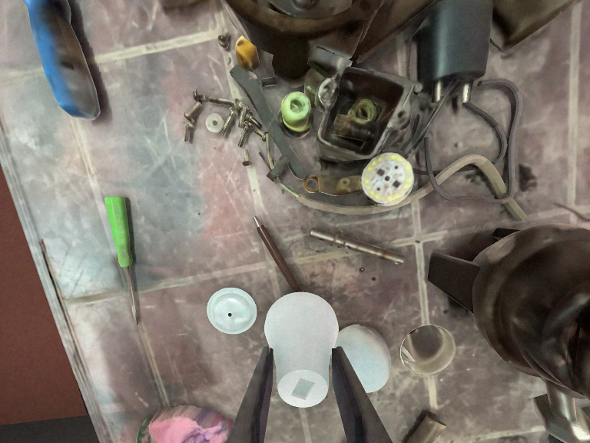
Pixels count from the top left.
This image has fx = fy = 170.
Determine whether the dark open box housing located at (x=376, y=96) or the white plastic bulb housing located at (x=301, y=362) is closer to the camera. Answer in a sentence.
Checking the dark open box housing located at (x=376, y=96) against the white plastic bulb housing located at (x=301, y=362), the one with less depth is the white plastic bulb housing.
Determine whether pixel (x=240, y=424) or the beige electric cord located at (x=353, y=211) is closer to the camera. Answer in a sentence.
Checking pixel (x=240, y=424) against the beige electric cord located at (x=353, y=211), the one with less depth is pixel (x=240, y=424).
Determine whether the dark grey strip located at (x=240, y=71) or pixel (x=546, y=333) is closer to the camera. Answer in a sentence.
Checking the dark grey strip located at (x=240, y=71) against pixel (x=546, y=333), the one with less depth is pixel (x=546, y=333).
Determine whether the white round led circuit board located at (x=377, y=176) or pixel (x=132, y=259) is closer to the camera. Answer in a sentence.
Checking the white round led circuit board located at (x=377, y=176) against pixel (x=132, y=259), the one with less depth is the white round led circuit board located at (x=377, y=176).
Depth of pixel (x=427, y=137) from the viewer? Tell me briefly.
Pixel (x=427, y=137) lies at roughly 14.7 cm from the camera.
